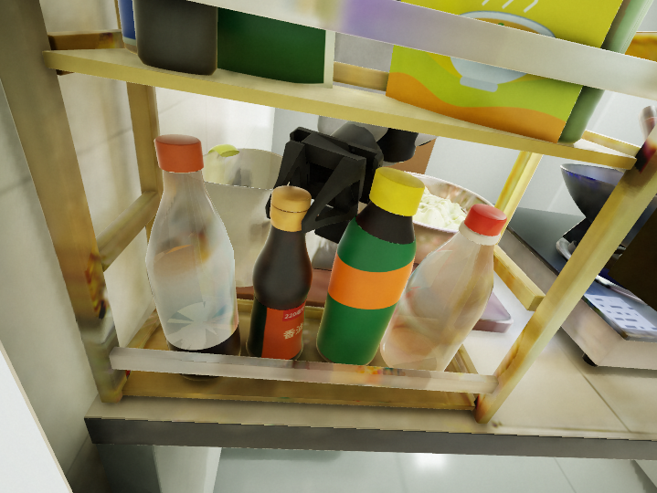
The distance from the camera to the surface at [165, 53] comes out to 19.2 cm.
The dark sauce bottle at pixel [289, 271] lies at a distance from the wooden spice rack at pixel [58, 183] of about 17.9 cm.
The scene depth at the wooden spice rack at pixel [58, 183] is 20.3 cm.
